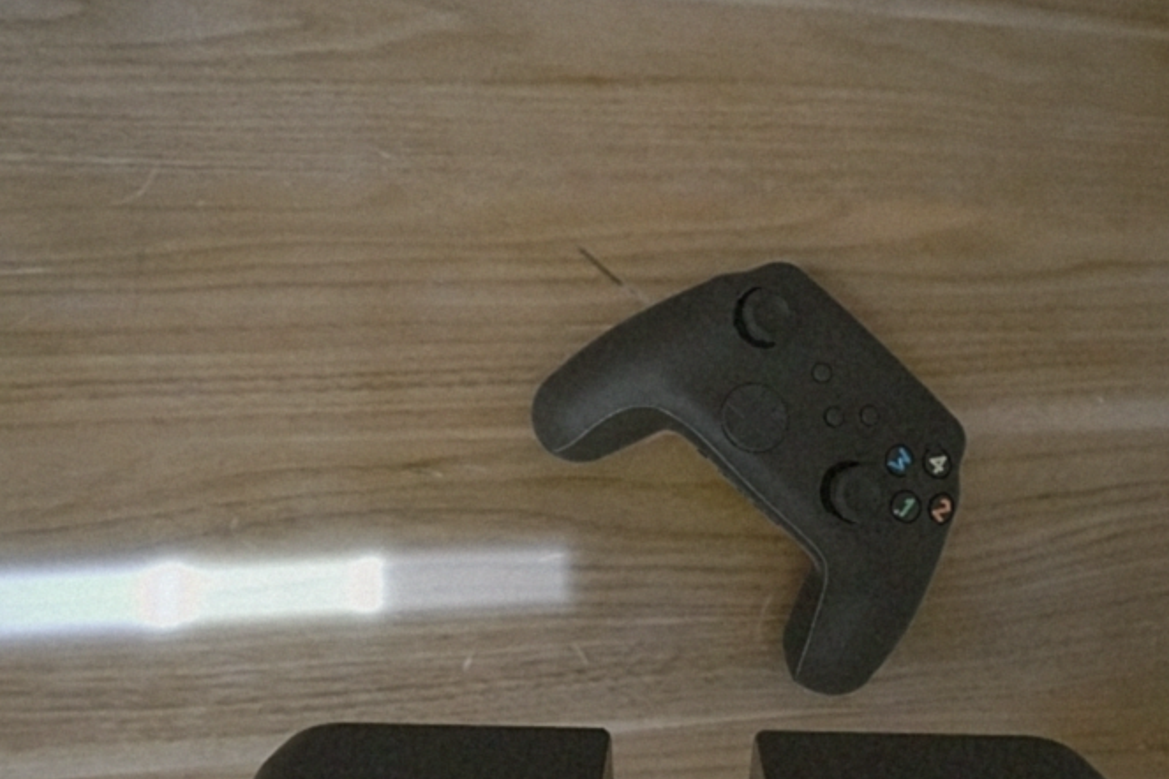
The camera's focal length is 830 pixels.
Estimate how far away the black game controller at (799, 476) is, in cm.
28.4
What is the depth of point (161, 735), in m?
0.275
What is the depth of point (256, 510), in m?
0.287
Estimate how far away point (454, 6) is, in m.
0.317
